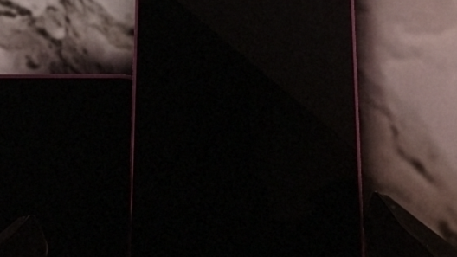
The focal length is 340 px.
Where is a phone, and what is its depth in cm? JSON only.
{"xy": [224, 53], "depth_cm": 11.0}
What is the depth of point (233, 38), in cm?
11.0
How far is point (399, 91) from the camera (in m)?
0.117
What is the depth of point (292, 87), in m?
0.108
